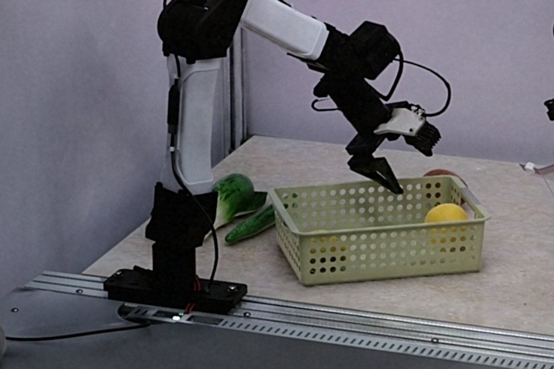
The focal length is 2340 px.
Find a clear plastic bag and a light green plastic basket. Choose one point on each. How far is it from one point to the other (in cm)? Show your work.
Clear plastic bag: pixel (552, 175), depth ≈ 339.2 cm
Light green plastic basket: pixel (384, 238), depth ≈ 337.6 cm
Offset across the image ≈ 26.1 cm
Depth offset = 339.2 − 337.6 = 1.6 cm
Total distance = √(offset across the image² + depth offset²) = √(26.1² + 1.6²) = 26.1 cm
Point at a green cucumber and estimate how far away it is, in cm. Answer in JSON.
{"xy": [249, 230], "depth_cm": 356.6}
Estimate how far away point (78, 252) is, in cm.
358.2
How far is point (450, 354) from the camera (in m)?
3.14
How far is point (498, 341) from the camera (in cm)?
318.4
